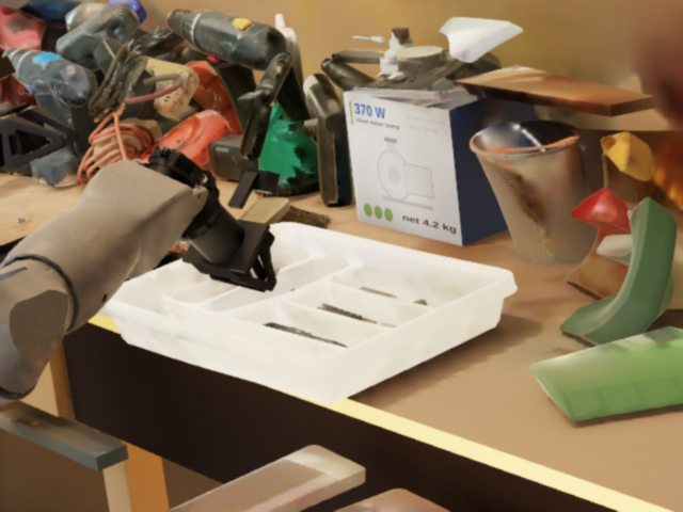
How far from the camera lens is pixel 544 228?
2480 millimetres

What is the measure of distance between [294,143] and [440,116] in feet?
1.239

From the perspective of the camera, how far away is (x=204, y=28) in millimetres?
2944

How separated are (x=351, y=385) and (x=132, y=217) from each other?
29.3 centimetres

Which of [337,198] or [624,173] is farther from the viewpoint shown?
[337,198]

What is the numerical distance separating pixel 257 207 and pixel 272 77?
0.723ft

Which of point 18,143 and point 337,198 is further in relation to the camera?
point 337,198

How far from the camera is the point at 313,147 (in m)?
2.897

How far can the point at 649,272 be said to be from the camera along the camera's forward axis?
2.172 metres

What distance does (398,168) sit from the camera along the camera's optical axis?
2.652 m

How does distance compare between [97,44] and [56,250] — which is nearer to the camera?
[56,250]

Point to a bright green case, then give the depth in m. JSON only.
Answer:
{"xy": [635, 380], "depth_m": 2.039}

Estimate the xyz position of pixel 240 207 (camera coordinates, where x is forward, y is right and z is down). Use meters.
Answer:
(2.363, -0.118, -0.057)

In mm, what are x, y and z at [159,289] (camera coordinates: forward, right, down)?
(2427, -219, 40)

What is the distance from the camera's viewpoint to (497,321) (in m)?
2.304

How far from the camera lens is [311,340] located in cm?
224.1

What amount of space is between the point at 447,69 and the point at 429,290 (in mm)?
385

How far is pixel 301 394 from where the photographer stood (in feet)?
7.114

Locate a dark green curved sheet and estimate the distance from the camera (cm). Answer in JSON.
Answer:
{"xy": [646, 287], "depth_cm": 216.2}
